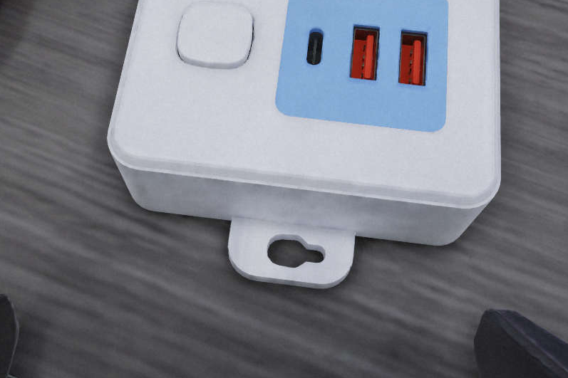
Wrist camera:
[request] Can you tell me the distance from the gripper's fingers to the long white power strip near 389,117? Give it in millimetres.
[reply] ~46 millimetres
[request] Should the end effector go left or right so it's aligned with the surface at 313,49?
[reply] right
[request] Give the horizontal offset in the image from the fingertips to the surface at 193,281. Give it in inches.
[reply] 0.5 inches left
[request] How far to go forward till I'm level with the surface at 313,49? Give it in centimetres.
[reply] ~5.1 centimetres
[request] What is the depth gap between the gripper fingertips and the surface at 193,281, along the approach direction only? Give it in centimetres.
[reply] ~2.1 centimetres
